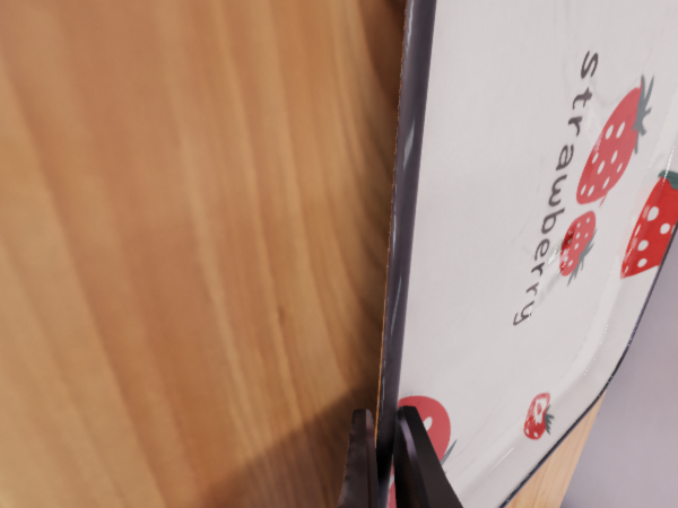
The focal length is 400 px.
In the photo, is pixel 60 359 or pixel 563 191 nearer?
pixel 60 359

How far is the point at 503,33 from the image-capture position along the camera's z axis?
0.333 feet

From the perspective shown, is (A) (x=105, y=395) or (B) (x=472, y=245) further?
(B) (x=472, y=245)

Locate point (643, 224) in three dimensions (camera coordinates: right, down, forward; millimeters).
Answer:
(192, -19, 255)

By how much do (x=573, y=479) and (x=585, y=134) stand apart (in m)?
0.494

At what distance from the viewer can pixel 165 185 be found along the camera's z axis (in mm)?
67

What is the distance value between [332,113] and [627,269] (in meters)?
0.272

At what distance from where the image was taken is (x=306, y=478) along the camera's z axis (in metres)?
0.125

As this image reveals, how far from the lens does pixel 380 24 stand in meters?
0.084

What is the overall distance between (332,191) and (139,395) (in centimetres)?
5.9

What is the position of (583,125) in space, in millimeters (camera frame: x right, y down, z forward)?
(91, -47, 150)

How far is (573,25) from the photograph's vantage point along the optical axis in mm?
121

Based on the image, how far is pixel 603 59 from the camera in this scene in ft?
0.464

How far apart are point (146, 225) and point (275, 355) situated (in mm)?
46

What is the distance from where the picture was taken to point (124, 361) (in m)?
0.073

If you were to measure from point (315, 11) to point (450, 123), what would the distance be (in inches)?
1.71

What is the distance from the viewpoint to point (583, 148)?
6.18 inches

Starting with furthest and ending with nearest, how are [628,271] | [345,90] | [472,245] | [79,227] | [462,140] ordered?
[628,271] → [472,245] → [462,140] → [345,90] → [79,227]

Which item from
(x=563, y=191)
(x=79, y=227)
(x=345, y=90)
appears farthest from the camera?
(x=563, y=191)

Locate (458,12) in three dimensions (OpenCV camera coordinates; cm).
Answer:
(2.6, -5.3, 8.9)

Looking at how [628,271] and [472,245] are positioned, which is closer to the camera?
[472,245]

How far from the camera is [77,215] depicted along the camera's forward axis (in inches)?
2.37
